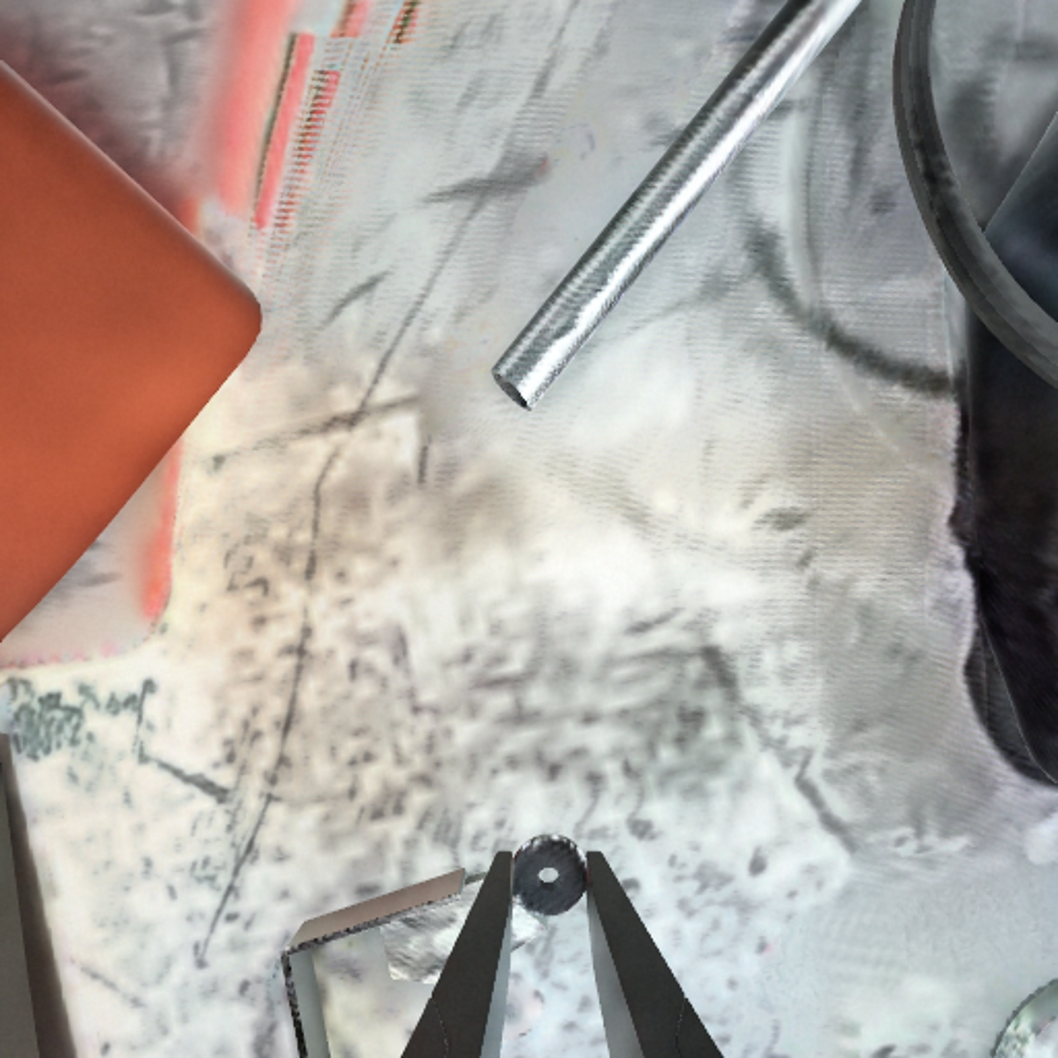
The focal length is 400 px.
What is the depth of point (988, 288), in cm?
10.4
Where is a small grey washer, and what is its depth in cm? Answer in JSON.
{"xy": [569, 852], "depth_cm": 10.1}
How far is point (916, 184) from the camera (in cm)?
11.5
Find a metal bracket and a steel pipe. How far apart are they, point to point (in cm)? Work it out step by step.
Metal bracket: at (418, 941), depth ≈ 15.1 cm
Steel pipe: at (544, 350), depth ≈ 14.3 cm
Gap across the image ≈ 22.4 cm
Depth gap = 15.1 - 14.3 = 0.8 cm
Distance = √(gap across the image² + depth gap²) = √(22.4² + 0.8²) = 22.4 cm
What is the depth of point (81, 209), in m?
0.106
